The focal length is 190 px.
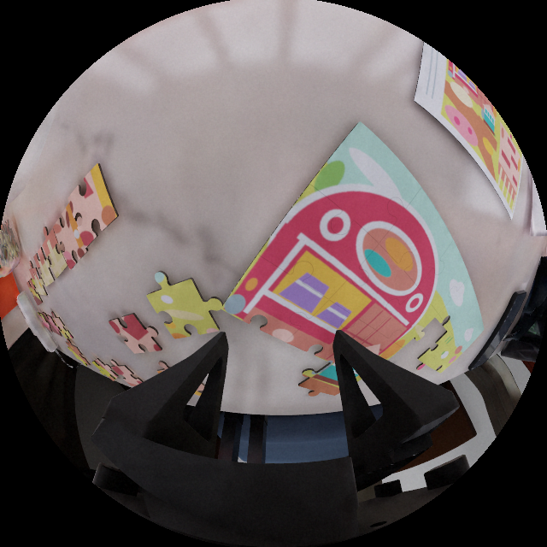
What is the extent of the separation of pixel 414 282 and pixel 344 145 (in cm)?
10.3

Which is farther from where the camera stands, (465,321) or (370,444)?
(465,321)

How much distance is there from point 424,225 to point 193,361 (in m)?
0.149

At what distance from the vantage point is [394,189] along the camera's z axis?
8.5cm

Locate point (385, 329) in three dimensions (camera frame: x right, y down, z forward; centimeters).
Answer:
(9.0, 4.5, 13.1)

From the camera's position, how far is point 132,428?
0.028 meters

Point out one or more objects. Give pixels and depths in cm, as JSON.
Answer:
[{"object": "partly assembled jigsaw puzzle", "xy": [361, 256], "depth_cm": 10.5}]

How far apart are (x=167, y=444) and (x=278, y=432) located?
4.343 ft

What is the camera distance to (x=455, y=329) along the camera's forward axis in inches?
5.44

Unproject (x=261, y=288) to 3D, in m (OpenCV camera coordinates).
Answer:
(-0.007, 0.009, 0.115)

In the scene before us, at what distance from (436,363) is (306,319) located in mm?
215

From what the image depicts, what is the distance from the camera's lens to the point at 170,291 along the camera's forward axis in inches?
4.66

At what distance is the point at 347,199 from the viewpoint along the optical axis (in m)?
0.090

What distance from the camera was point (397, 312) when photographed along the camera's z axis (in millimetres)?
124

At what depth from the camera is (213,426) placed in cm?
7.0

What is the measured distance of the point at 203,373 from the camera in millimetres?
70

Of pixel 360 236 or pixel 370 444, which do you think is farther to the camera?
pixel 360 236

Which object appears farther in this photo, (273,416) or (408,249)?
(273,416)
